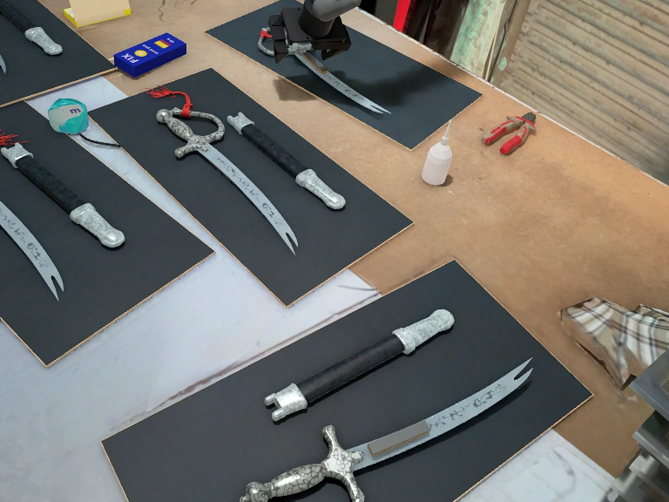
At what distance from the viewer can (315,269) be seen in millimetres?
829

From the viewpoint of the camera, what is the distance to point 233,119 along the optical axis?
1013mm

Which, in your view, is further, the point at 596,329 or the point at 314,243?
the point at 314,243

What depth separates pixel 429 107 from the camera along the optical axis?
1.130 meters

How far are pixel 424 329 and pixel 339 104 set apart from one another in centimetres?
51.6

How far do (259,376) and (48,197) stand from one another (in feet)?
1.396

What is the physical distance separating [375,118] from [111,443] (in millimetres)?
704

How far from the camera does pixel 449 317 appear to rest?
784 millimetres

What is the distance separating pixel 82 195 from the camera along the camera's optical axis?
2.873 ft

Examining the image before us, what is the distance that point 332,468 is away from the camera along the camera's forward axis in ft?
2.057

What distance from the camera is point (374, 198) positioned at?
942mm

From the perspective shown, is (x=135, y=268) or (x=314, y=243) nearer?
(x=135, y=268)

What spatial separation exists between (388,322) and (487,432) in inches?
7.13

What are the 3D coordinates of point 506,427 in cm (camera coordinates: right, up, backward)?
(20.1, -20.6, -69.9)

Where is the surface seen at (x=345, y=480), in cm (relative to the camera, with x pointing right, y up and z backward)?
(1.1, -23.8, -62.1)

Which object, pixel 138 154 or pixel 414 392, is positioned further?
pixel 138 154

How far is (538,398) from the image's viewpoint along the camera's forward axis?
2.395 feet
